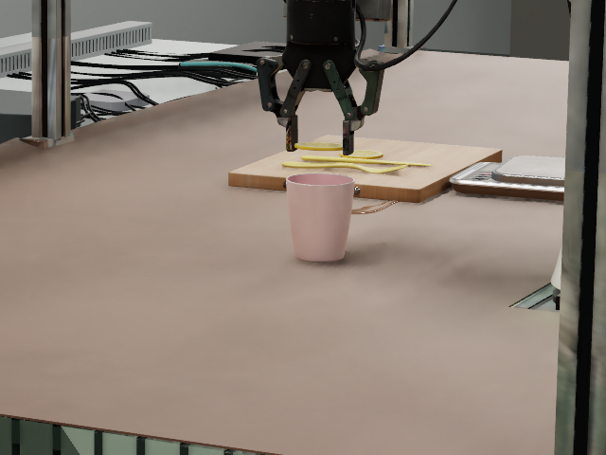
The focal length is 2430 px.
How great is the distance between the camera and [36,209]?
2.90 metres

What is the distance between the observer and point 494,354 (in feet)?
7.38

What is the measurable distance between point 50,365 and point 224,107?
1563 millimetres

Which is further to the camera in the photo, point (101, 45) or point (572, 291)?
point (101, 45)

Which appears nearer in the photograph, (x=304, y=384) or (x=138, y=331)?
(x=304, y=384)

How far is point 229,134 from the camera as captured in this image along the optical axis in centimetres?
346.6

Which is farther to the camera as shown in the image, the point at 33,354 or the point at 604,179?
the point at 33,354

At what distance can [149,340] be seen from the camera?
2278mm

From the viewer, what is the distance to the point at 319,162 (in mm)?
3140

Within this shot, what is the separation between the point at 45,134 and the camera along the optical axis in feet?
10.94

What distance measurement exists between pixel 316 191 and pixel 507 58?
5.882ft

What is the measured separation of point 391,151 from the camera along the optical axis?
10.614 ft

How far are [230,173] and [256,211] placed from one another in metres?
0.17

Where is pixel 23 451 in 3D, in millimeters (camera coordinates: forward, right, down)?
(2024, -233, 186)

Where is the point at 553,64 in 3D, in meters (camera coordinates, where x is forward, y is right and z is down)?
(4.258, 0.438, -0.284)

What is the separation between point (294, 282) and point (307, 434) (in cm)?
56.0

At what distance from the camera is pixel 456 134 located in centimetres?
349.7
